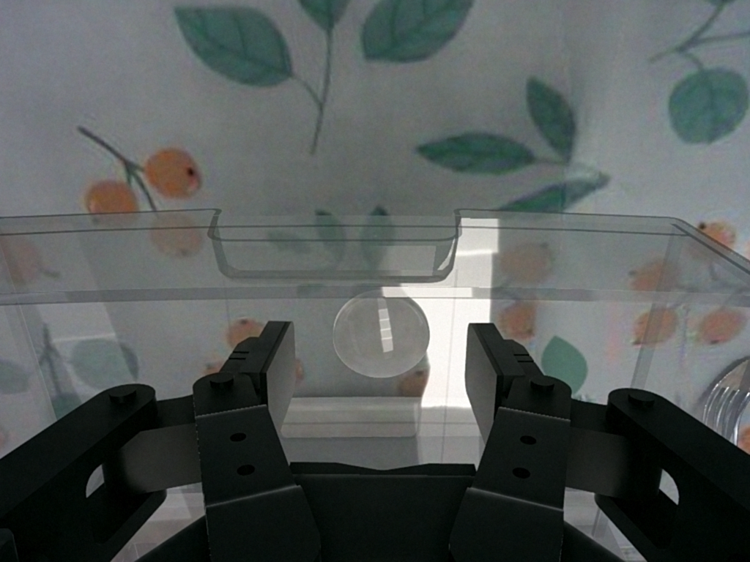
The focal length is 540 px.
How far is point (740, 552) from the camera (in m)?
0.08
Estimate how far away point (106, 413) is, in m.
0.10
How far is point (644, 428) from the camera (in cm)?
9.8
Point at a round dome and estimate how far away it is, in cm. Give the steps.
Position in the image: (397, 332)
Endpoints: (333, 338), (429, 338)
Size in the image = 429 - 333 = 96 px
True size ≈ 3.0 cm
Distance from the camera = focal length · true size / size in the image = 540 · 3.0 / 96 = 16.9 cm
